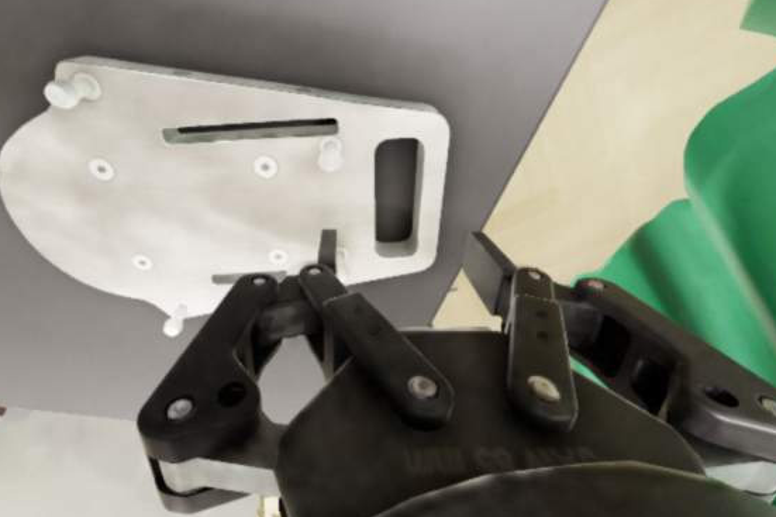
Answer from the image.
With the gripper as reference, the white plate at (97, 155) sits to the left.
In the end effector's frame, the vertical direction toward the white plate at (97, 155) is up.
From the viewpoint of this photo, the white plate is 20.1 centimeters away.
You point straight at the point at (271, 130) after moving 7.1 centimeters to the left and 4.6 centimeters up.
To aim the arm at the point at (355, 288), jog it 1.6 centimeters to the left and 8.7 centimeters down.
